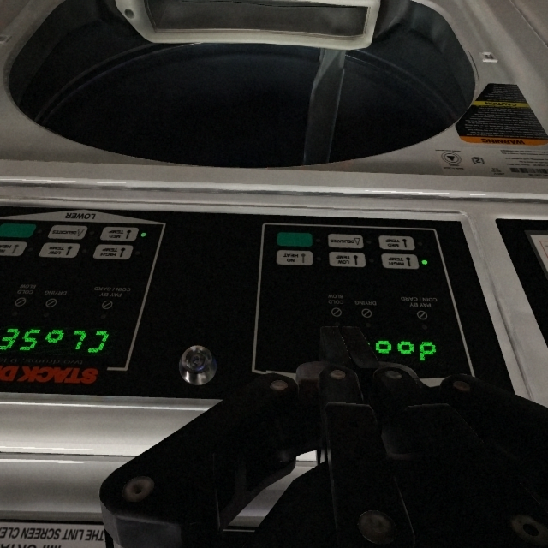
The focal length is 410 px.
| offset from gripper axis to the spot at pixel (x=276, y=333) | Left by 23 millimetres, down by 20 millimetres |
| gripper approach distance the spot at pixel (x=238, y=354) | 50 millimetres |
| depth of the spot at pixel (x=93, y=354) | 222 millimetres |
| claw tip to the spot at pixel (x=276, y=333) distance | 67 millimetres |
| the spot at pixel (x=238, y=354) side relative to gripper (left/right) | Left |
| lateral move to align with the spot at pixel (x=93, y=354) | Left by 121 millimetres |
